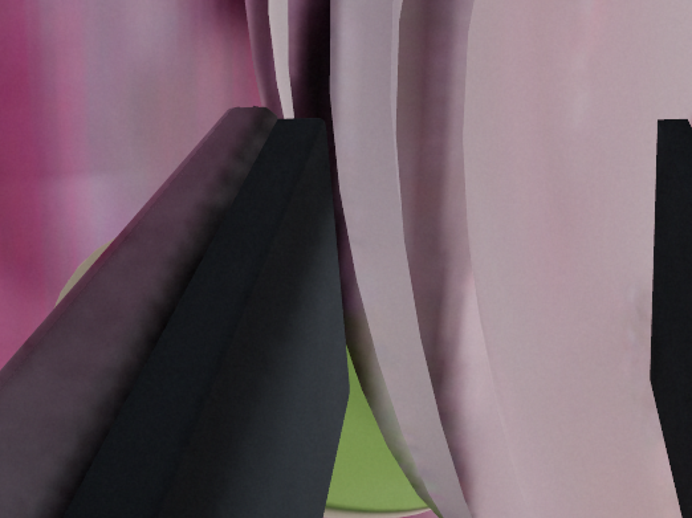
[INFO] measured depth of the point at (687, 480): 6.5 cm
[INFO] spatial distance the point at (488, 159) to the point at (275, 35): 2.5 cm
[INFO] measured distance the point at (455, 228) to the point at (557, 97): 4.1 cm
